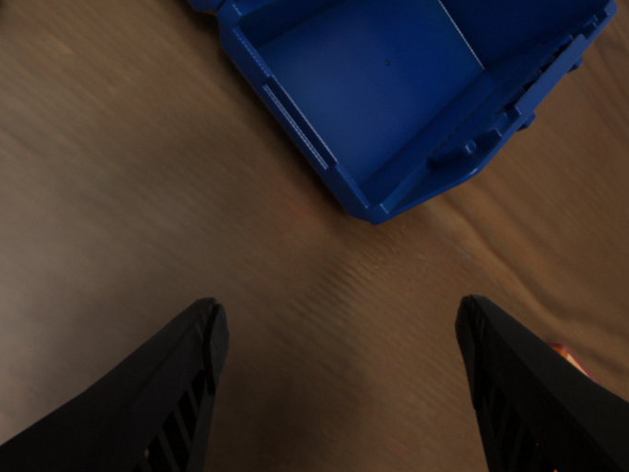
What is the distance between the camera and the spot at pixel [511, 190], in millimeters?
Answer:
I'd say 270 mm.
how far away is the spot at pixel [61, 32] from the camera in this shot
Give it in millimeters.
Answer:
Maybe 166 mm.
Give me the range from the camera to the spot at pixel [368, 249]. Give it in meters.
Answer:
That's 0.217 m.
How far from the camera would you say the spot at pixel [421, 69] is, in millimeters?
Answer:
About 242 mm from the camera.
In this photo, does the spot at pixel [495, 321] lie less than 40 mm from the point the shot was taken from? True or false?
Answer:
False.
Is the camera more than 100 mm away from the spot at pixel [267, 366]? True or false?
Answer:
True.
